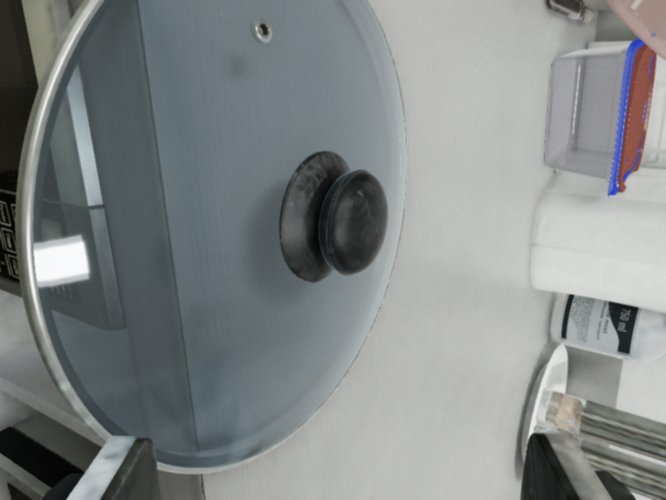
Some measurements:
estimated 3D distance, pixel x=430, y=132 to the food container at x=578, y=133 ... 31.6 cm
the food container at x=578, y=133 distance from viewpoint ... 64.6 cm
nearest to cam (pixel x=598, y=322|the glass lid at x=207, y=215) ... the glass lid at x=207, y=215
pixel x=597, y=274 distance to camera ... 66.8 cm
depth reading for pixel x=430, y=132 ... 41.5 cm
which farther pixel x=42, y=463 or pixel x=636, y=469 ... pixel x=636, y=469
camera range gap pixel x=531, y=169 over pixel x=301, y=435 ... 31.0 cm
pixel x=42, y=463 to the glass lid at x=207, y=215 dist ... 49.9 cm
